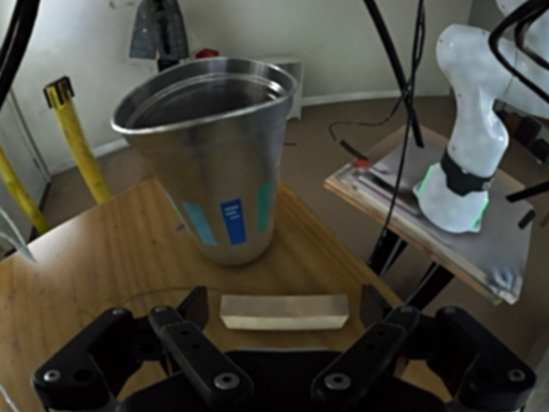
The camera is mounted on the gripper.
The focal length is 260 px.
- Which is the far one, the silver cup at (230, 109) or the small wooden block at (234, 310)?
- the silver cup
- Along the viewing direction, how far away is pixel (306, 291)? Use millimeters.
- about 177 mm
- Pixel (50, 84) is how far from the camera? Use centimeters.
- about 45.5 cm
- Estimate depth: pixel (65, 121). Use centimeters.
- about 54.0 cm
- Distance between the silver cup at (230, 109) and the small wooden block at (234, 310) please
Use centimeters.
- about 13.3 cm
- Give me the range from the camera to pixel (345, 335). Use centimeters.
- about 15.3 cm
